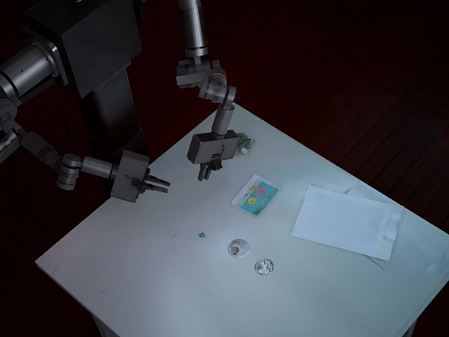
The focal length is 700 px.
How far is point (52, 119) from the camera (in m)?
3.648
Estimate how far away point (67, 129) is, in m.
3.239
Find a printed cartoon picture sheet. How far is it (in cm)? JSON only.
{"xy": [253, 196], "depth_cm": 227.3}
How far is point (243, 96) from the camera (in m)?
3.595
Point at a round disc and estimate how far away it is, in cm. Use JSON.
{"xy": [240, 250], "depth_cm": 215.5}
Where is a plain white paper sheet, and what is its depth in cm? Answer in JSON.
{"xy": [349, 218], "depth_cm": 218.2}
